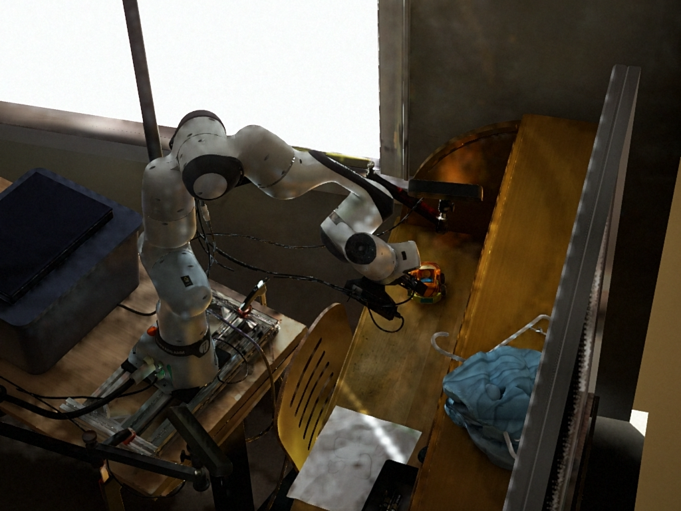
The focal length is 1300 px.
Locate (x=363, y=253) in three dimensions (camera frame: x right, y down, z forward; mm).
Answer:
(49, -5, 2790)

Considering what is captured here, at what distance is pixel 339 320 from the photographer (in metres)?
3.271

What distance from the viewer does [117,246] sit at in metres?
3.183

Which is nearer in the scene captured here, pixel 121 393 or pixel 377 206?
pixel 377 206

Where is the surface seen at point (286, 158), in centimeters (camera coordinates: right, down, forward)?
(-11.1, -20.1, 268.8)

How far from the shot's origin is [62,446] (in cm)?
251.2

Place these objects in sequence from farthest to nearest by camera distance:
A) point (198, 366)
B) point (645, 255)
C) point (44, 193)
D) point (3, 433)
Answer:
1. point (645, 255)
2. point (44, 193)
3. point (198, 366)
4. point (3, 433)

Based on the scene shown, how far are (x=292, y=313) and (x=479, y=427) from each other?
170.1 centimetres

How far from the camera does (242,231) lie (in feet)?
12.718

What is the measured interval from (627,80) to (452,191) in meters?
1.170

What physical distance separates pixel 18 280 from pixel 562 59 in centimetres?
140.2

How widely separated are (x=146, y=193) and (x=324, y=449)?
73.8cm

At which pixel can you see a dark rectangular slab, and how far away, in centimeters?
(41, 242), 314.4 centimeters

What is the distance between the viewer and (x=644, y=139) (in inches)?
127.94

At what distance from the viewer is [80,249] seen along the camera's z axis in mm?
3173

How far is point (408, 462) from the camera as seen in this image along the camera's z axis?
116.13 inches

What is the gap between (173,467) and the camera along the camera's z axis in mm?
2440
